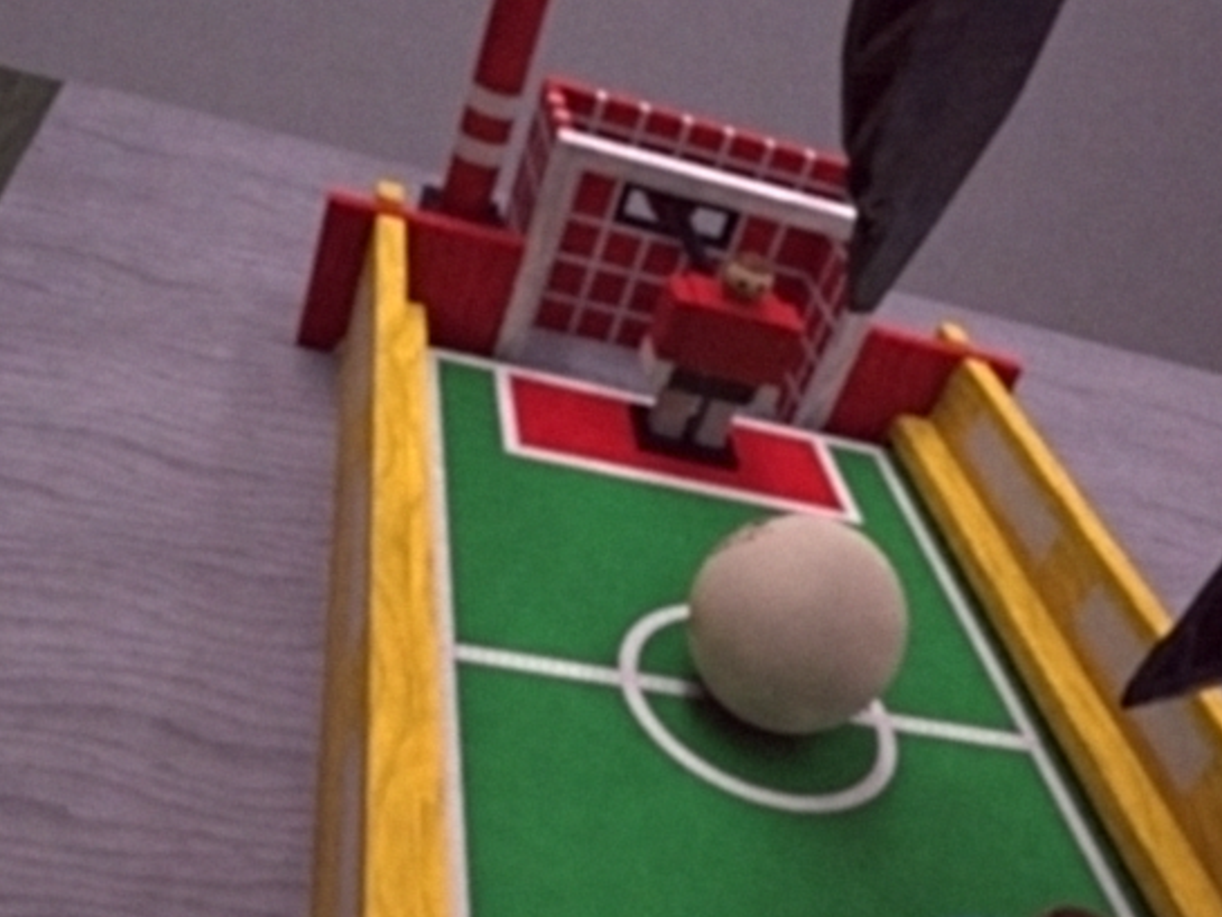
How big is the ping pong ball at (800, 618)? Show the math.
Real size ≈ 3.9 cm
Endpoints: (719, 700), (874, 546)
Apparent size = √((874 - 719)² + (700 - 546)²) = 218 px
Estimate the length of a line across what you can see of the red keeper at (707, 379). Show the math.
Real size ≈ 5.2 cm
Endpoints: (678, 459), (754, 253)
Apparent size = √((754 - 678)² + (459 - 253)²) = 220 px
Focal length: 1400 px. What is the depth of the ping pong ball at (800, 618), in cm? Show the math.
Distance = focal length × real size / apparent size = 1400 × 3.9 / 218 = 25.0 cm
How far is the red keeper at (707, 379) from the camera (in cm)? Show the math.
Distance = focal length × real size / apparent size = 1400 × 5.2 / 220 = 33.1 cm
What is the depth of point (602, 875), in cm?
21.7
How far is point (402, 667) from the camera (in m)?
0.195
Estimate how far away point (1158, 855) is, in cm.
25.2
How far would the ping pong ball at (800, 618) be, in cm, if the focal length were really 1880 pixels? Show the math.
Distance = focal length × real size / apparent size = 1880 × 3.9 / 218 = 33.6 cm
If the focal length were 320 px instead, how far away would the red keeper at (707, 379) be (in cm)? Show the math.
Distance = focal length × real size / apparent size = 320 × 5.2 / 220 = 7.6 cm
